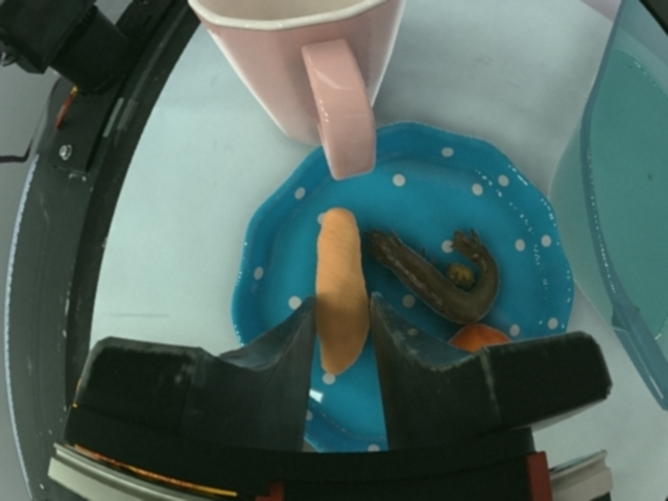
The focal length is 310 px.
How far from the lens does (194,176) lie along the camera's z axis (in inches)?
7.29

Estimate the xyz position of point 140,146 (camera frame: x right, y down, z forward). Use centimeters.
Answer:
(-14.6, -7.8, 19.0)

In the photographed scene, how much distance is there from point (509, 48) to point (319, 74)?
0.214 metres

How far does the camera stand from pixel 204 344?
17.6 cm

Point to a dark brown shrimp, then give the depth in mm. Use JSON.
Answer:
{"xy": [468, 310], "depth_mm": 149}

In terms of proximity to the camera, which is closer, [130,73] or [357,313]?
[357,313]

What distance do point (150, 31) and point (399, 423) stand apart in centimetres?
33.2

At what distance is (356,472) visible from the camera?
23 millimetres

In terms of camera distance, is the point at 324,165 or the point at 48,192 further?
the point at 48,192

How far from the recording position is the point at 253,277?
15.7 cm

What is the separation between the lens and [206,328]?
0.177 m

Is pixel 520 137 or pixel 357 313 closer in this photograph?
pixel 357 313

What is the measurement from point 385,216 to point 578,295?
0.500ft

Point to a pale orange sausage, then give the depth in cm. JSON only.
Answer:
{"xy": [343, 300], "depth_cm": 13.9}

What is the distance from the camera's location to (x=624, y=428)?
0.152 m

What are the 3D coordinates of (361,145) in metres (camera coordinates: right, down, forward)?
(0.008, -0.032, 0.089)

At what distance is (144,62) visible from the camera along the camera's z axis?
19.6 centimetres

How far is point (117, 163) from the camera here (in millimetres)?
197

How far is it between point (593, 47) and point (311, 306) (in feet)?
1.185
